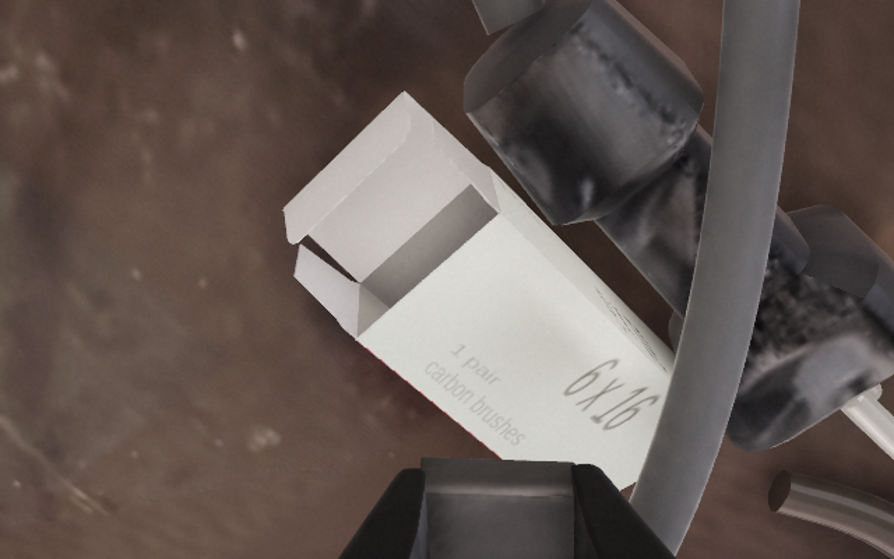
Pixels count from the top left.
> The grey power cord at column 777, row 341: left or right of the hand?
right
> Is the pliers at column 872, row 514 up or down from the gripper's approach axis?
down
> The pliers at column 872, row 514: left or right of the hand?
right
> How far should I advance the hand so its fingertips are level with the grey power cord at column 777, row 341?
2.9 centimetres
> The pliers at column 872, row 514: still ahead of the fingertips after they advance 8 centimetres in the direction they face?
no
